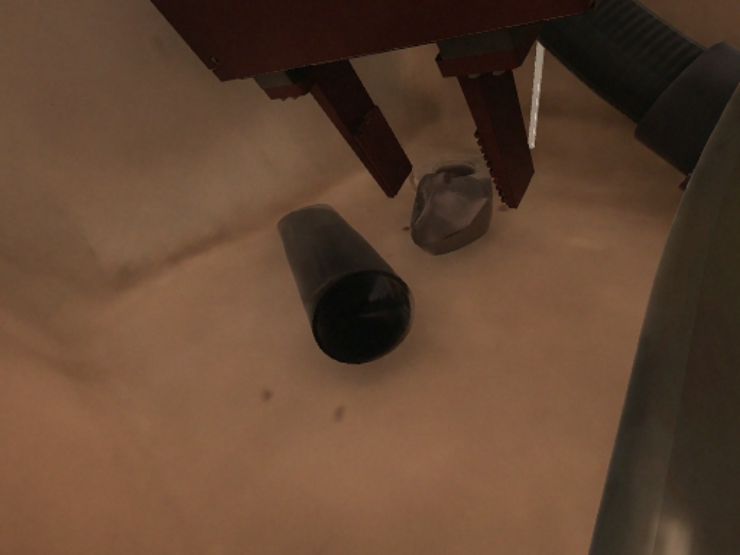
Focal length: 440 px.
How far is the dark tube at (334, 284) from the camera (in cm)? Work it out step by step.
Actual size ~ 3.2 cm
Edge pixels: (300, 297), (389, 265)
Apparent size = sqrt((389 - 300)**2 + (297 - 265)**2) = 95 px
Depth = focal length * actual size / apparent size = 440 * 3.2 / 95 = 14.8 cm
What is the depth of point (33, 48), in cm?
17.1
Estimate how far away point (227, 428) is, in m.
0.142
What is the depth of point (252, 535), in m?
0.113
